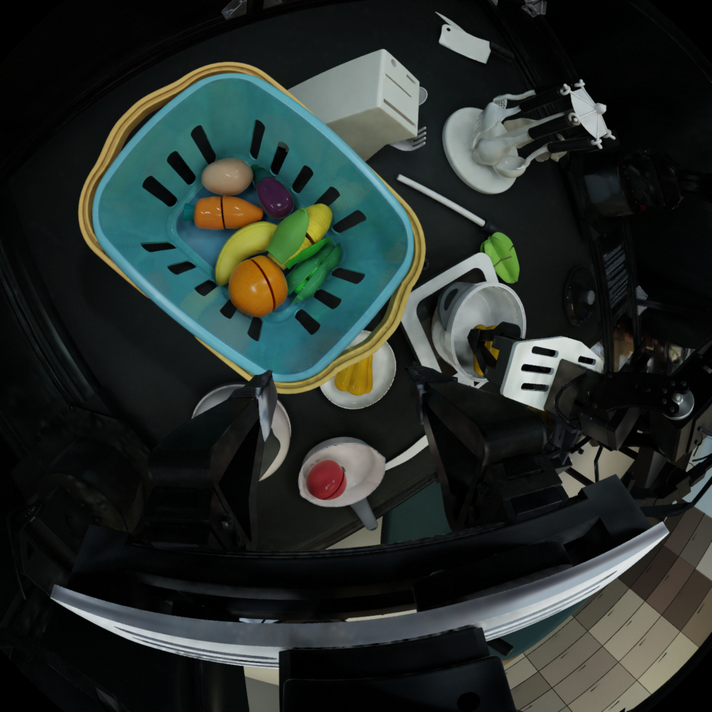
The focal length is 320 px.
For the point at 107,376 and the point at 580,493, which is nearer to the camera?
the point at 580,493

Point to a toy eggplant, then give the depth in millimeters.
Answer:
(268, 199), 285 millimeters

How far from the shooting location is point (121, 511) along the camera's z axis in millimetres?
246

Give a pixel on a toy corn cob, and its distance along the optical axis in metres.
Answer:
(287,243), 0.276 metres

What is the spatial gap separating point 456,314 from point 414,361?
0.184 metres

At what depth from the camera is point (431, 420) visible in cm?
12.6

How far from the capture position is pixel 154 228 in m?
0.254

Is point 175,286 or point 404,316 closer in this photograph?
point 175,286

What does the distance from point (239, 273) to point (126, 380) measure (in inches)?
7.95

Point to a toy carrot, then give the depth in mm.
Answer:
[212,206], 264 mm

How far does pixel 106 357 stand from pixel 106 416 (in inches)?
2.74

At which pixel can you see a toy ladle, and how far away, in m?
(504, 167), 0.347 m

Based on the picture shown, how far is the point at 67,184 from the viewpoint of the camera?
0.739 feet

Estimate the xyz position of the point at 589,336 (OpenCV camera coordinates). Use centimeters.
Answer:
(49.1, -4.1, 54.0)

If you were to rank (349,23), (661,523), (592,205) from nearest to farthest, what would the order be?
(661,523) → (349,23) → (592,205)

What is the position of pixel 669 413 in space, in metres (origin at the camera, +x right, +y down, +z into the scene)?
(0.190, 0.035, 0.123)

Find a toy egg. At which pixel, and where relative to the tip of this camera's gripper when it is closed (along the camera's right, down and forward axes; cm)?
(224, 174), offset (-12.0, -18.5, 10.1)

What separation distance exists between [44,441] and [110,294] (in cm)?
21.8

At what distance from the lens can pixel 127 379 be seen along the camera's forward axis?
12.28 inches

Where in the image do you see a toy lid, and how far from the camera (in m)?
[579, 295], 0.475 m

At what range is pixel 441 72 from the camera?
31.9 cm

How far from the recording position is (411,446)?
449mm

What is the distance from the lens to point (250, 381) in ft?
0.445
